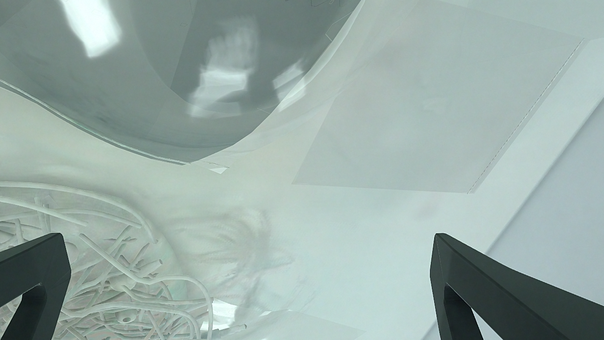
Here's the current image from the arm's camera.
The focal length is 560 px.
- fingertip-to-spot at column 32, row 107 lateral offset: 8cm to the left
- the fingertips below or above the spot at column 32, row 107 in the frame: below
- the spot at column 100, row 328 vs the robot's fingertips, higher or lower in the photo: lower
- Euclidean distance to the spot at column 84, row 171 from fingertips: 11cm
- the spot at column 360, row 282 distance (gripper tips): 22cm
